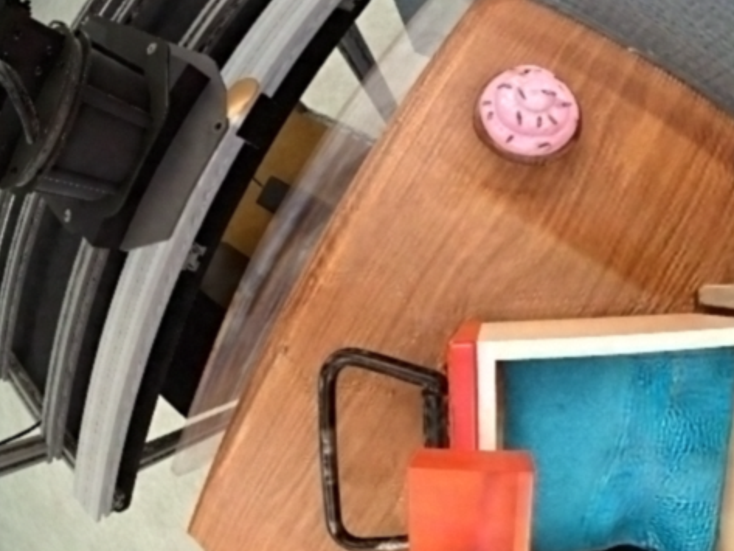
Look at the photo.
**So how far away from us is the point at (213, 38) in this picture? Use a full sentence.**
Looking through the camera, the point at (213, 38) is about 28.4 cm away.

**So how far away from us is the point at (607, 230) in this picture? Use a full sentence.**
Looking through the camera, the point at (607, 230) is about 18.7 cm away.

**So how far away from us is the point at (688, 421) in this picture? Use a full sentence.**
Looking through the camera, the point at (688, 421) is about 12.3 cm away.

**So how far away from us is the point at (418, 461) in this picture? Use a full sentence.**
Looking through the camera, the point at (418, 461) is about 8.6 cm away.

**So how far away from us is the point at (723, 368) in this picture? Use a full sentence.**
Looking through the camera, the point at (723, 368) is about 11.7 cm away.

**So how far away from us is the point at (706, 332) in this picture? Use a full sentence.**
Looking through the camera, the point at (706, 332) is about 9.8 cm away.

